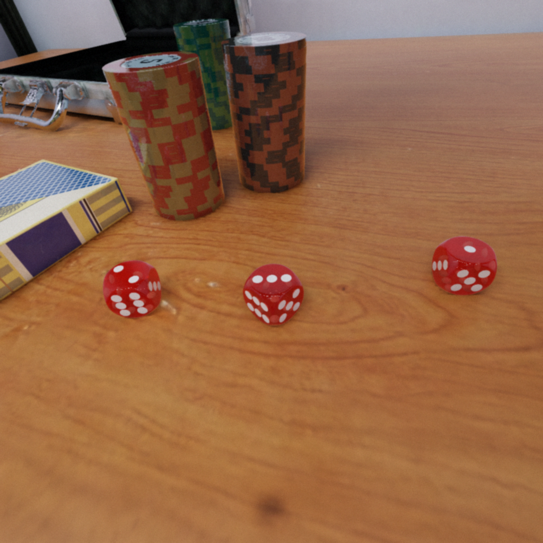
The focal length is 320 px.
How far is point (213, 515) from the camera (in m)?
0.074
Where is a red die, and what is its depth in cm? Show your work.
Location: (134, 279)
Endpoints: (103, 294), (160, 284)
Span in pixels = √((160 - 103)² + (294 - 284)²) = 58 px
Real span ≈ 2.1 cm
Distance = focal length · real span / span in pixels = 320 · 2.1 / 58 = 11.6 cm
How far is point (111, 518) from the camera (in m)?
0.075
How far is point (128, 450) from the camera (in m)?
0.086
